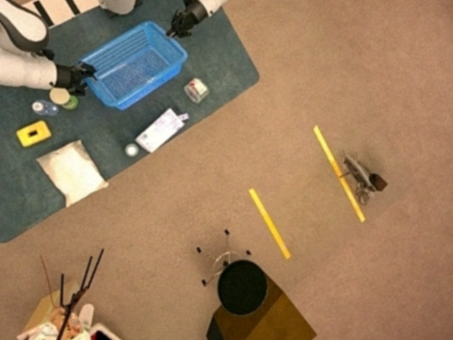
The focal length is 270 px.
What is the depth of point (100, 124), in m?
1.204
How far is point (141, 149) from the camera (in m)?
1.242
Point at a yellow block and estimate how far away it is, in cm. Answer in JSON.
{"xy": [40, 131], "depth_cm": 112.5}
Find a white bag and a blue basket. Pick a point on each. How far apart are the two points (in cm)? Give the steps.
White bag: at (78, 170), depth: about 113.0 cm
Blue basket: at (137, 91), depth: about 89.6 cm
Difference in the image plane: about 42.4 cm
Depth difference = 113.0 - 89.6 = 23.4 cm
Total distance = sqrt(difference in the image plane^2 + depth difference^2) = sqrt(42.4^2 + 23.4^2) = 48.4 cm
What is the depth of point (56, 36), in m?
1.174
